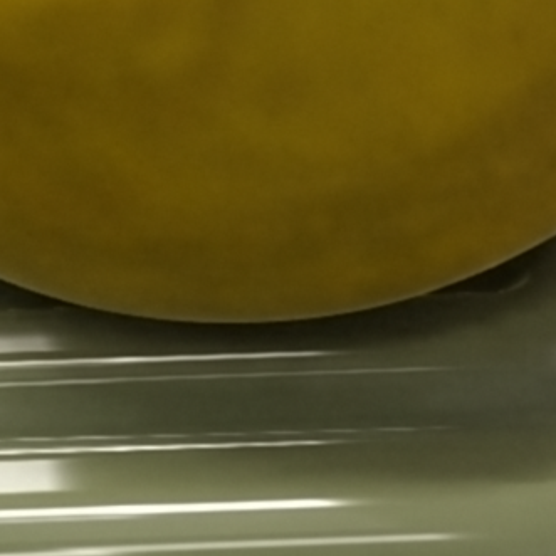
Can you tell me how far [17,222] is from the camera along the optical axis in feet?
0.233

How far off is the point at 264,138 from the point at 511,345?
0.027 m

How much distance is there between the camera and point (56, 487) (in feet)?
0.257

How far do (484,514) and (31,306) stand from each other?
0.116ft

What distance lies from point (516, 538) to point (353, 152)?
0.028m

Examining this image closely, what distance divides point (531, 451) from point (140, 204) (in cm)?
3.2

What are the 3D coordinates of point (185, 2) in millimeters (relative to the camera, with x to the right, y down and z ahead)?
(-5, -14, 61)

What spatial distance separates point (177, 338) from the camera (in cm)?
8.3

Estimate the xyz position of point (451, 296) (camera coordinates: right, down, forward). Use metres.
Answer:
(0.012, 0.001, 0.085)

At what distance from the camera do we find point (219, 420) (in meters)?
0.081

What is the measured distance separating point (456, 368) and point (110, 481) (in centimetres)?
2.4

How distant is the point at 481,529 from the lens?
7.7 cm

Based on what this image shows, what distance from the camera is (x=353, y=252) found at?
0.071 metres

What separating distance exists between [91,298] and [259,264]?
0.013m

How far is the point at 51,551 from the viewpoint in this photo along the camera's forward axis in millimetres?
76

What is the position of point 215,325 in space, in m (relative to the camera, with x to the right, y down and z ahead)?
(-0.004, 0.003, 0.083)

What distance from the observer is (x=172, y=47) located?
2.46 inches

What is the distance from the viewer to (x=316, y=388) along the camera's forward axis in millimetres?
81
